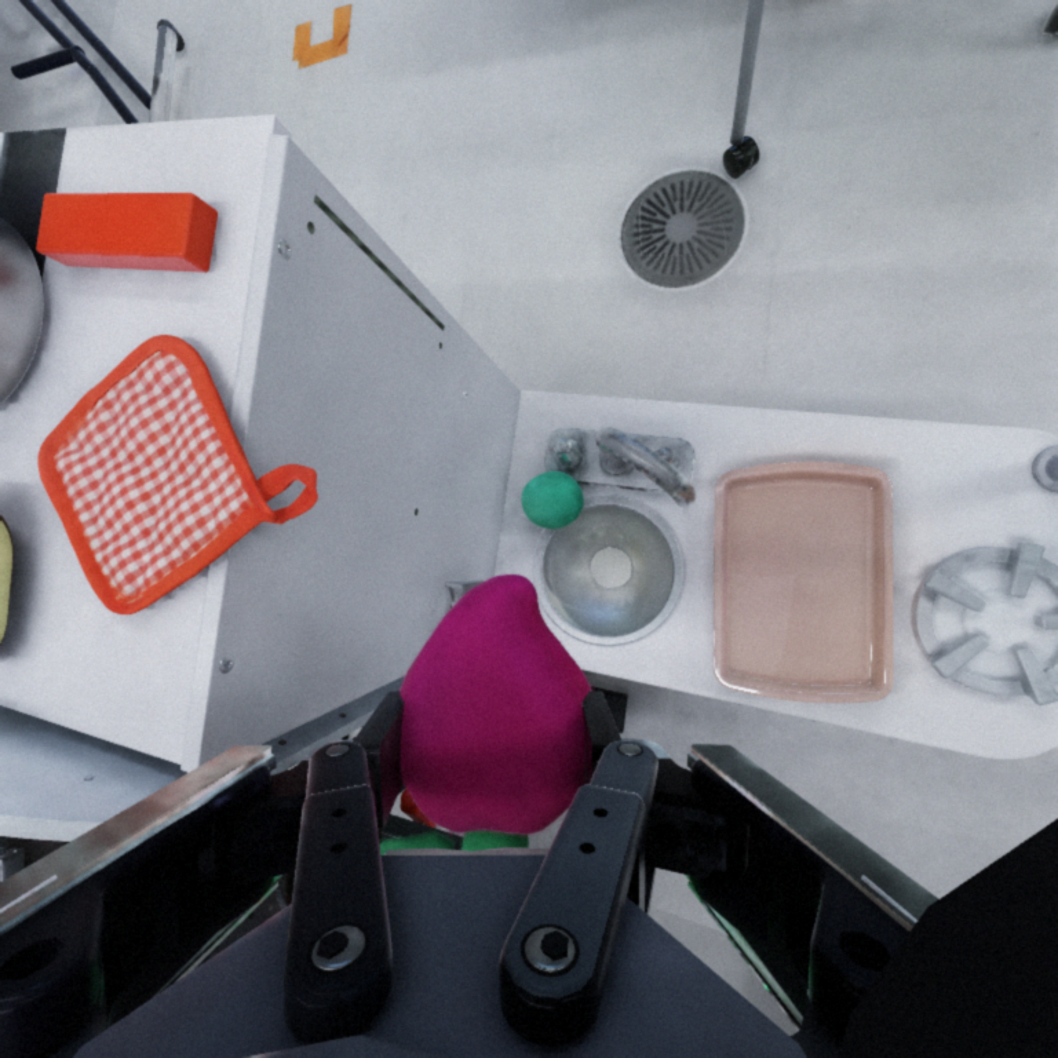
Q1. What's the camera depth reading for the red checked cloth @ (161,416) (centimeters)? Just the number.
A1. 23.7

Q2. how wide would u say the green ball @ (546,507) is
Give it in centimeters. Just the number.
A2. 6.5

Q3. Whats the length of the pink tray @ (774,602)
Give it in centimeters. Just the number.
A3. 22.2

